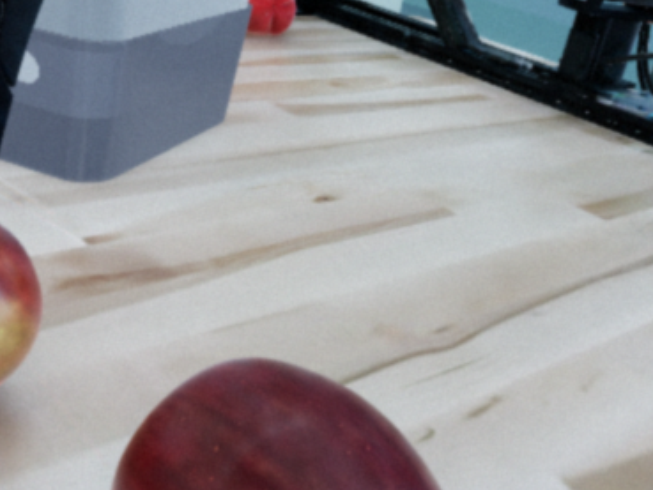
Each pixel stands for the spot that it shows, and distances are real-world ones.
dist the point at (x=169, y=326) to the point at (x=230, y=246): 84mm
the point at (x=169, y=326) depth value: 343mm
depth to the point at (x=230, y=246): 419mm
depth of the point at (x=225, y=119): 600mm
